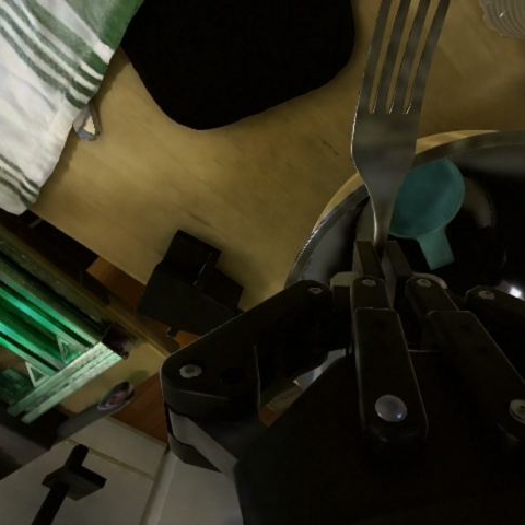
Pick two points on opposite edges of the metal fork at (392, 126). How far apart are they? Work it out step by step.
Real size: about 2.6 cm
Opposite edges: (354, 117), (417, 132)
Size in the image = sqrt((417 - 354)^2 + (132 - 117)^2) = 65 px
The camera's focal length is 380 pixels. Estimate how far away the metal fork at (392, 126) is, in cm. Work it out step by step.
Distance = focal length * real size / size in the image = 380 * 2.6 / 65 = 15.2 cm
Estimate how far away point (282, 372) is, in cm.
11.2
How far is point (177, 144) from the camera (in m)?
0.327
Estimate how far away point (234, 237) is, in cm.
37.4
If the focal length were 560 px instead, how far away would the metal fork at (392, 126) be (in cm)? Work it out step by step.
Distance = focal length * real size / size in the image = 560 * 2.6 / 65 = 22.4 cm
